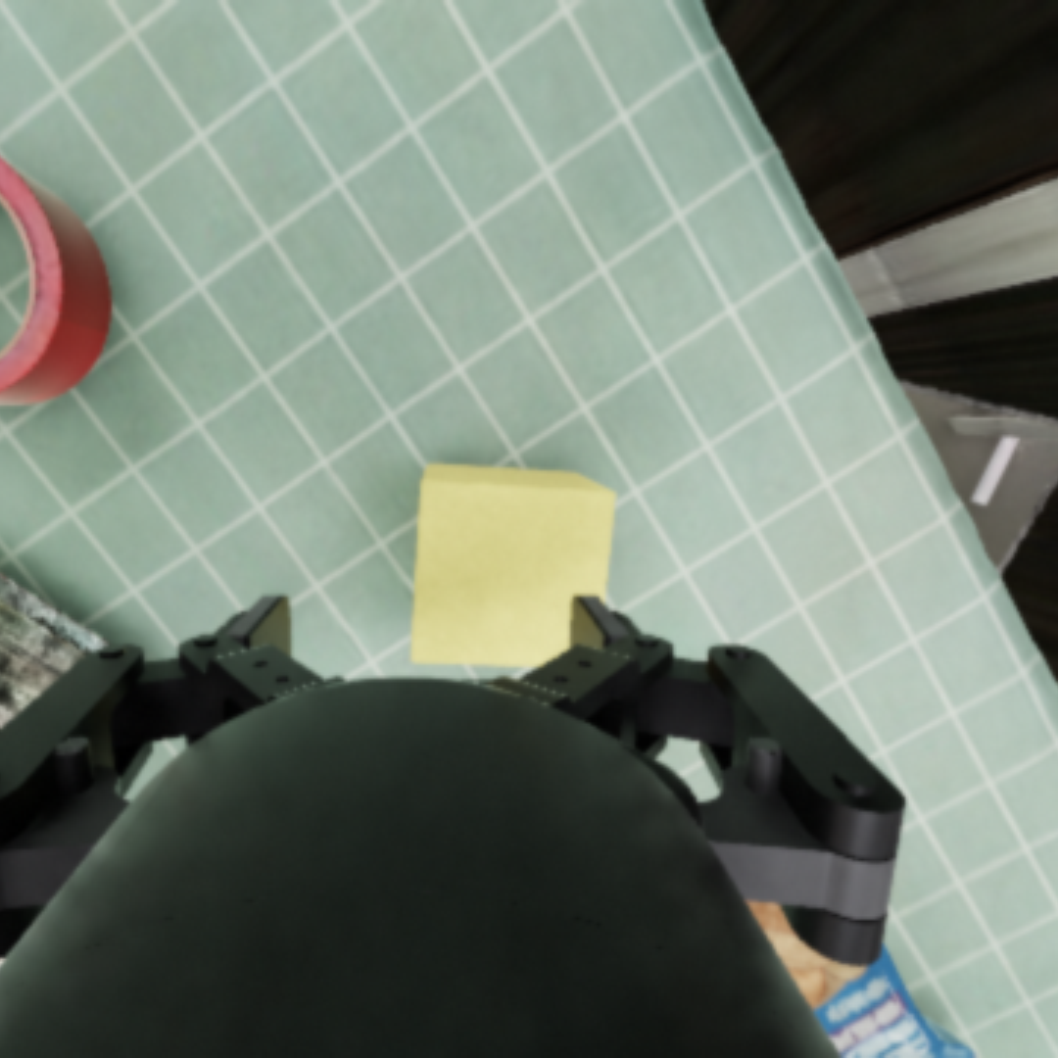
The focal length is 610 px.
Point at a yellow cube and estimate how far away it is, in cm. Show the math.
Pixel: (471, 595)
Opposite edges: (507, 666), (519, 470)
Apparent span = √((519 − 507)² + (666 − 470)²) = 196 px
Real span ≈ 7.9 cm
Depth = focal length × real span / apparent span = 610 × 7.9 / 196 = 24.6 cm
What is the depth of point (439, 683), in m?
0.061
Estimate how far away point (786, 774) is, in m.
0.094
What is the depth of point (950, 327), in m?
0.526
